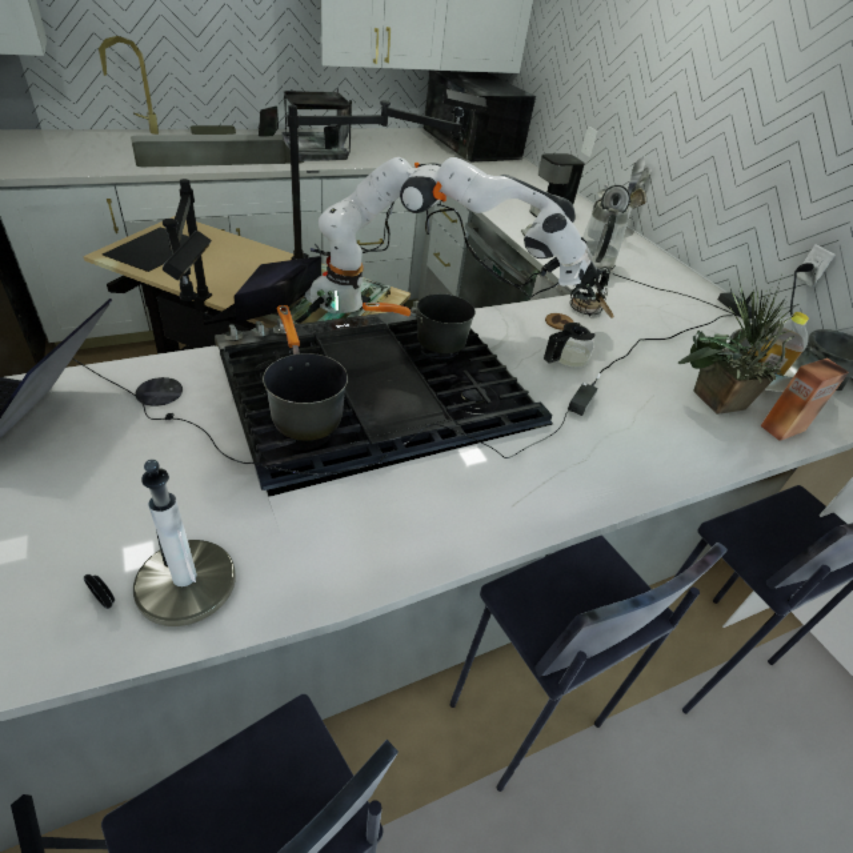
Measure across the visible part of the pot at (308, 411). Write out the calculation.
Actual size ≈ 19.1 cm
Opposite edges: (266, 368), (347, 381)
Size in pixels = √((347 − 266)² + (381 − 368)²) = 82 px
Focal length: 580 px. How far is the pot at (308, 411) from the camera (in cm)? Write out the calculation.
Distance = focal length × actual size ÷ size in pixels = 580 × 19.1 ÷ 82 = 135.1 cm
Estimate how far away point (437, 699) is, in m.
1.893
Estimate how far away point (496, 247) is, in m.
2.616
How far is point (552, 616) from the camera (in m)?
1.414
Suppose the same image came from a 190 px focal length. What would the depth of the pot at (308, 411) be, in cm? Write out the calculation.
Distance = focal length × actual size ÷ size in pixels = 190 × 19.1 ÷ 82 = 44.3 cm
